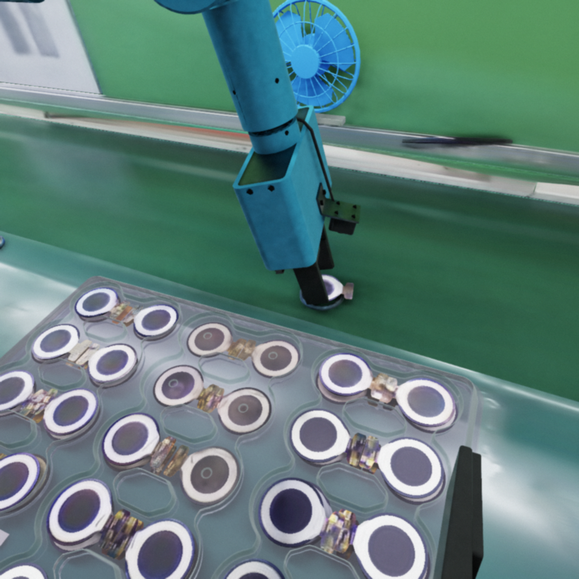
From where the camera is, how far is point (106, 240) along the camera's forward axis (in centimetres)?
59.5

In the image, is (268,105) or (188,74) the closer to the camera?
(268,105)

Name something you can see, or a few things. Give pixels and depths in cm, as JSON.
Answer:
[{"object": "clear plastic tray", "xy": [246, 368], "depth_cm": 37.4}]

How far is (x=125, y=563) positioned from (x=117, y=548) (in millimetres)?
12

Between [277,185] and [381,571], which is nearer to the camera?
[381,571]

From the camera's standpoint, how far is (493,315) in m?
0.45

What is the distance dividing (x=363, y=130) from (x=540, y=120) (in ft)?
0.75

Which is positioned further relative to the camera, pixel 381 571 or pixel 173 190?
pixel 173 190

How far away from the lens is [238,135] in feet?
2.45

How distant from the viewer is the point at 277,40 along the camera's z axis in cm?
31.6

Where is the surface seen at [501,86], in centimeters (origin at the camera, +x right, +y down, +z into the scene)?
(26.4, -25.4, 54.7)

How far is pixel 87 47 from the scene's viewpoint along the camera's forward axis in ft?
2.58

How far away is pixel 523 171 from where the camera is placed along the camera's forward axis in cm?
58.8

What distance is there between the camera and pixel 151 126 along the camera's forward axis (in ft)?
2.69

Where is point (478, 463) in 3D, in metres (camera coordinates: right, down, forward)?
(0.065, 0.060, 0.151)

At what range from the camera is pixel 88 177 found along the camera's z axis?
729 mm

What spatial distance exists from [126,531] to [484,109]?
606 millimetres

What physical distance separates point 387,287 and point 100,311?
0.30 meters
